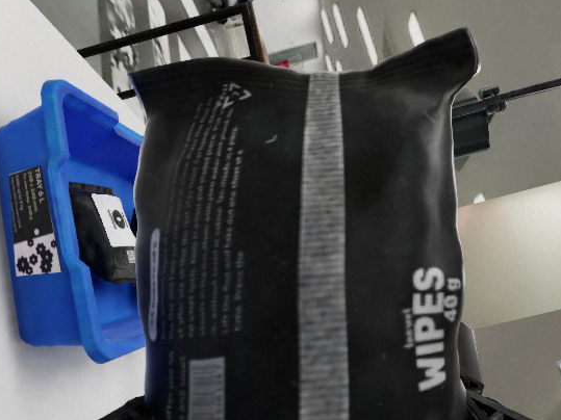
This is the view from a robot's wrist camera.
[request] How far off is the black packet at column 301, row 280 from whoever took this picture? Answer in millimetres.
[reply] 78
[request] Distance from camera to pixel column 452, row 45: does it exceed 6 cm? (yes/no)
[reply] Yes
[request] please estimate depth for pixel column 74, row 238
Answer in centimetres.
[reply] 34.0
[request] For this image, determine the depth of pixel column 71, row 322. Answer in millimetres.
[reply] 335
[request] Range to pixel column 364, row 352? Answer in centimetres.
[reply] 7.4
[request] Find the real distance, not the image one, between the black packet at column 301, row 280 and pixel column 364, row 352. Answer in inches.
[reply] 0.7
